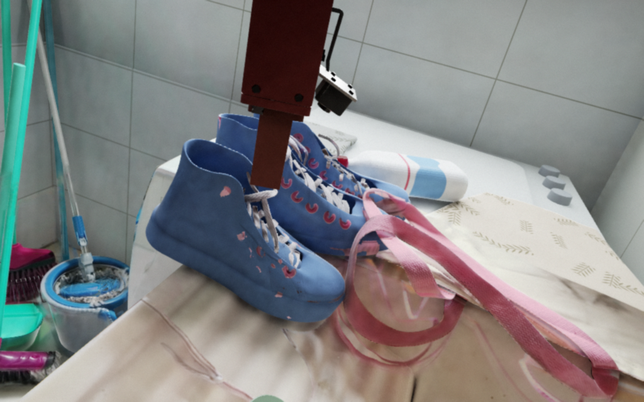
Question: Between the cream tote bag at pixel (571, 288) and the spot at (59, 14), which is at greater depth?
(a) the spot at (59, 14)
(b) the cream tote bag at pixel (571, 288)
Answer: (a) the spot at (59, 14)

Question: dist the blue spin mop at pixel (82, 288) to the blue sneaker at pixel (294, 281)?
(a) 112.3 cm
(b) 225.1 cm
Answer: (a) 112.3 cm

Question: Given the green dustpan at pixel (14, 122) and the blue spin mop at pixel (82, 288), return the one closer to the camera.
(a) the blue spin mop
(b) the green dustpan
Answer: (b) the green dustpan

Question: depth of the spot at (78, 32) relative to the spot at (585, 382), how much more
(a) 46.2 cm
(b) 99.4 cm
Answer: (b) 99.4 cm

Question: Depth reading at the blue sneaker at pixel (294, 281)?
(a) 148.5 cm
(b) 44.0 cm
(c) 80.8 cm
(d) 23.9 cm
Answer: (b) 44.0 cm

